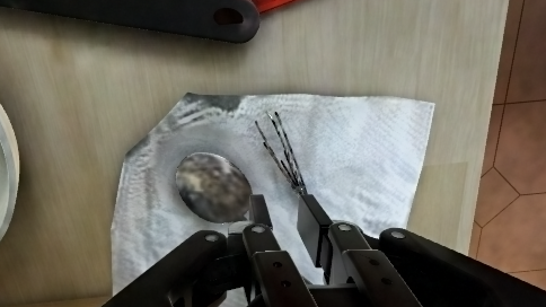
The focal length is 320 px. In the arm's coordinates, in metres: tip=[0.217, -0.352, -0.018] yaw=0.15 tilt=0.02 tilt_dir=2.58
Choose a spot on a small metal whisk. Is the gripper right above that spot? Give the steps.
Small metal whisk: pixel (297, 190)
Spot straight below the gripper: (268, 182)
Error right in the picture ≈ 0.018 m
Error up in the picture ≈ -0.003 m
Picture right, in the arm's axes = (cos(yaw), sin(yaw)) = (cos(0.15), sin(0.15)) = (0.989, 0.149)
Picture up, in the arm's axes = (-sin(yaw), cos(yaw)) = (-0.149, 0.989)
Move = error right · picture right + error up · picture up = 0.018 · (0.989, 0.149) + (-0.003) · (-0.149, 0.989) = (0.018, 0.000) m
New position = tip + move = (0.217, -0.352) + (0.018, 0.000) = (0.235, -0.352) m
Distance to move = √(0.018² + 0.000²) = 0.018 m
Lined up (within 0.02 m)? 0.018 < 0.02, so yes
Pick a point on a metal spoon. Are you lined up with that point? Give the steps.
Metal spoon: pixel (201, 174)
Spot straight below the gripper: (268, 182)
Error right in the picture ≈ -0.043 m
Error up in the picture ≈ 0.009 m
Picture right, in the arm's axes = (cos(yaw), sin(yaw)) = (cos(0.15), sin(0.15)) = (0.989, 0.149)
Picture up, in the arm's axes = (-sin(yaw), cos(yaw)) = (-0.149, 0.989)
Move = error right · picture right + error up · picture up = -0.043 · (0.989, 0.149) + 0.009 · (-0.149, 0.989) = (-0.044, 0.002) m
New position = tip + move = (0.217, -0.352) + (-0.044, 0.002) = (0.173, -0.350) m
Distance to move = √((-0.044)² + 0.002²) = 0.044 m
Lined up (within 0.02 m)? 0.044 ≥ 0.02, so no
